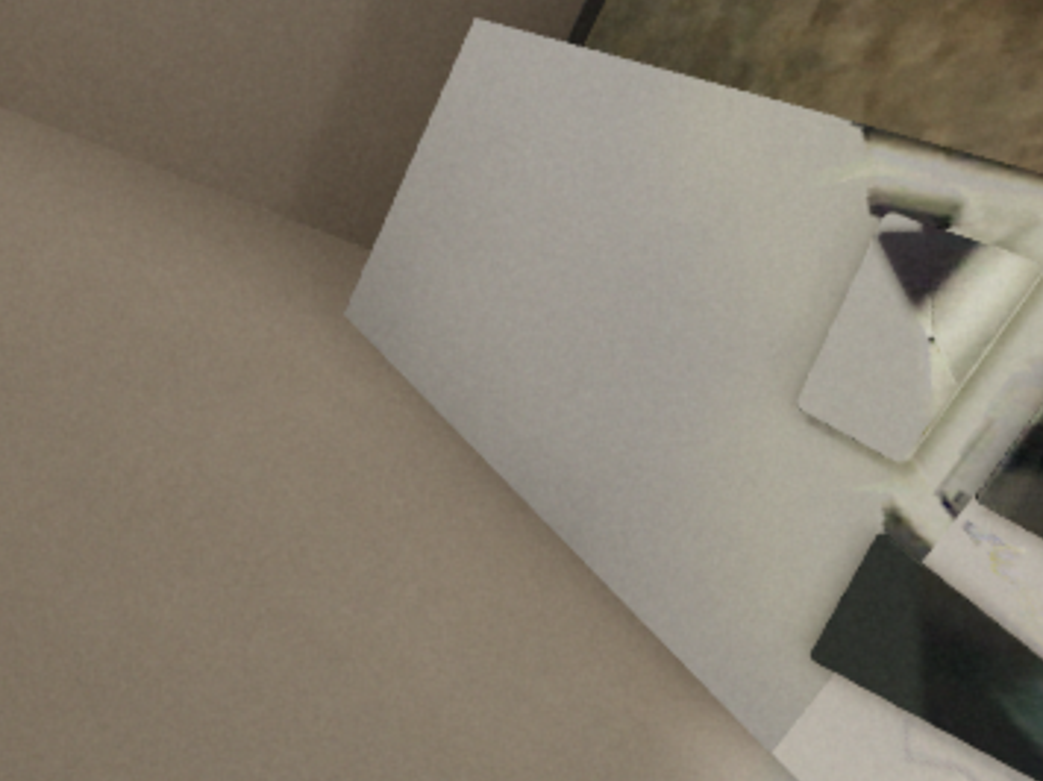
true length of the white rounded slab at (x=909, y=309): 0.22 m.
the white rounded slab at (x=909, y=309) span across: 0.14 m.
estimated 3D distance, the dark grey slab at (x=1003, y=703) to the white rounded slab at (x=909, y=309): 0.37 m.
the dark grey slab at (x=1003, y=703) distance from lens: 0.55 m.
